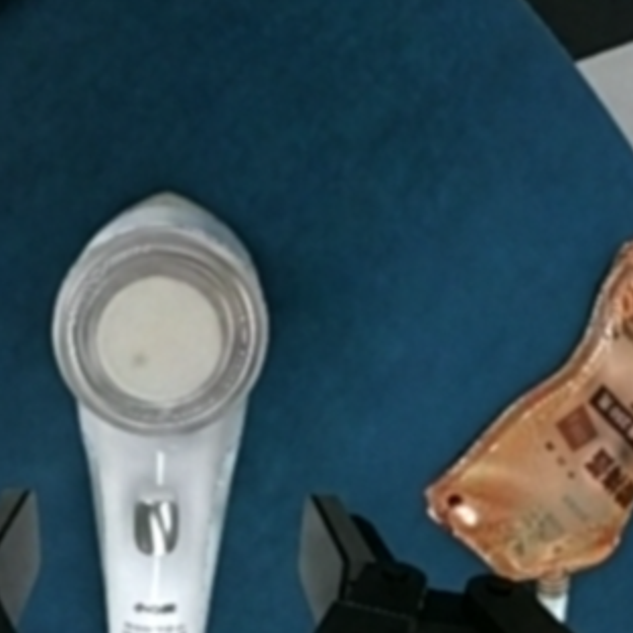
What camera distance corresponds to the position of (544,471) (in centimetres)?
29.1

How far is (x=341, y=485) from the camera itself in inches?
11.08

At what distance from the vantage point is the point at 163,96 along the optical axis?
0.248 metres

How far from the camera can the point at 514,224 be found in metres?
0.284

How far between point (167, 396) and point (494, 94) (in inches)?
8.08

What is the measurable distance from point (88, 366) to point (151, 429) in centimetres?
2.3

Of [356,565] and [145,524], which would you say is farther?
[145,524]

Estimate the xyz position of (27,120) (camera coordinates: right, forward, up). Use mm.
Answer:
(-109, 238, 82)

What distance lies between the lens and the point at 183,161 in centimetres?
25.3

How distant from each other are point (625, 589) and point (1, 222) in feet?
1.199

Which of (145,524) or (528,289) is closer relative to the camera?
(145,524)

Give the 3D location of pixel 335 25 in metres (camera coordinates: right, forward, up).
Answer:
(0.013, 0.259, 0.121)

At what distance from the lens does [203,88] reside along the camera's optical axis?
0.251 m

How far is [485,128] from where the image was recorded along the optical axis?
0.908 ft

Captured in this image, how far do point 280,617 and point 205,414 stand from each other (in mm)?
166

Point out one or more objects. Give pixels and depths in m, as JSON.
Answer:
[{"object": "orange drink pouch", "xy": [579, 420], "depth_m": 0.292}]

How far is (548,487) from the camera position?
292 millimetres
